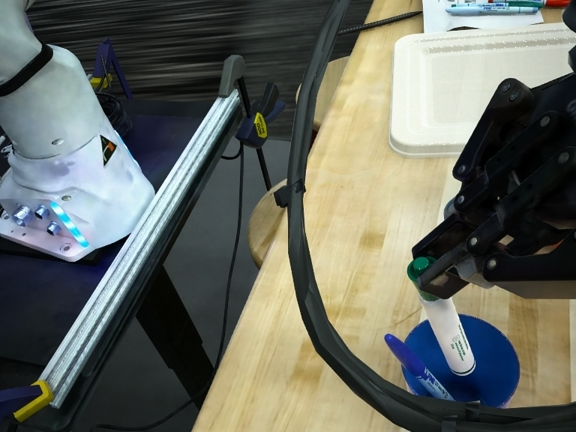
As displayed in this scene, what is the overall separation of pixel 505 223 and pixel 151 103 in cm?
83.9

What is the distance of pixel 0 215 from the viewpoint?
2.643ft

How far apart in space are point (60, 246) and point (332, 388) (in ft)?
1.378

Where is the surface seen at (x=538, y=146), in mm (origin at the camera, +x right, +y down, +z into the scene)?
(115, -32, 255)

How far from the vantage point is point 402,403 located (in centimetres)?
13.5

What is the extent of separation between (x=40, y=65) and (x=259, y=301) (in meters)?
0.326

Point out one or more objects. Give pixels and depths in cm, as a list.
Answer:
- thin black rod [376,23]: 93.3 cm
- green capped marker [443,311]: 32.3 cm

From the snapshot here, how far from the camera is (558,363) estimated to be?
19.08 inches

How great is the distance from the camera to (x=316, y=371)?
0.518 meters

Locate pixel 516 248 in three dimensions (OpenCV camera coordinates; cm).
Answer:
(11.2, 1.6, 27.4)

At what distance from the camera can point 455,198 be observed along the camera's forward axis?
29.4 centimetres

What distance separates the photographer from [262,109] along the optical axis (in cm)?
103.2

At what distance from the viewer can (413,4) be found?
3.189 feet

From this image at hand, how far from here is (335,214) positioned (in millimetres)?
653

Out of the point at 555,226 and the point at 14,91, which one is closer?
the point at 555,226

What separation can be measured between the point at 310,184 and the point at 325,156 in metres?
0.054

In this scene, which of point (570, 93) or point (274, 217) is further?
point (274, 217)

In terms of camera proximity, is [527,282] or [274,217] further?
[274,217]
